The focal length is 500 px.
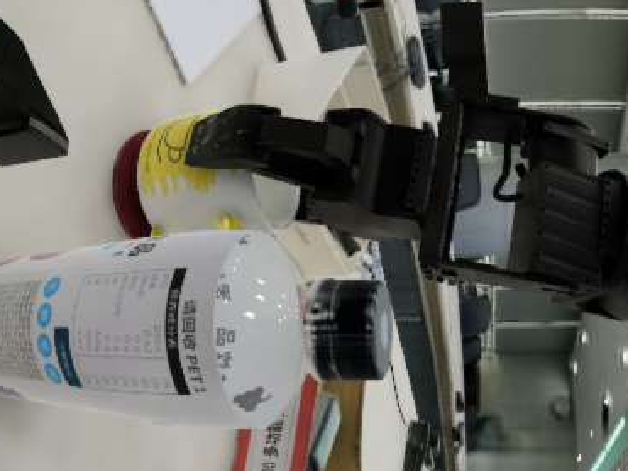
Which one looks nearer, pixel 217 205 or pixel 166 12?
pixel 217 205

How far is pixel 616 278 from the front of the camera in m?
0.230

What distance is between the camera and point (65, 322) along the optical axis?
14.5 centimetres

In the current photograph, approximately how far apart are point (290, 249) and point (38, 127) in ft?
1.502

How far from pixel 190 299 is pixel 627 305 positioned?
10.72 inches

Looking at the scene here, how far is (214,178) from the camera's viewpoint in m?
0.290

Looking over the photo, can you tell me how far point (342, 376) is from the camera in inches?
5.47

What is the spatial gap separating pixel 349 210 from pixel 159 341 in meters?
0.157

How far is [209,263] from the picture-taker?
5.38 inches

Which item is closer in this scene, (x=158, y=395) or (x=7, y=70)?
(x=7, y=70)

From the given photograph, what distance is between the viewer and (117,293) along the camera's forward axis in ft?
0.464

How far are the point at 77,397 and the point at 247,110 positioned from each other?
6.69 inches

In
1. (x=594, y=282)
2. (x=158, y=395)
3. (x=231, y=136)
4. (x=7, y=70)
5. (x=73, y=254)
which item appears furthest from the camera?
(x=231, y=136)

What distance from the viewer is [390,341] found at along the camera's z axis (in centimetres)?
15.2

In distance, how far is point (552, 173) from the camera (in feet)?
0.785

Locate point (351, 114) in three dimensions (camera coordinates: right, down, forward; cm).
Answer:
(2.0, -6.7, 26.8)

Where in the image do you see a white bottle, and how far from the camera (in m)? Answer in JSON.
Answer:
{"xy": [236, 319], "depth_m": 0.131}

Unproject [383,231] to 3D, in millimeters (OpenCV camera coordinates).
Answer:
(42, -3, 299)
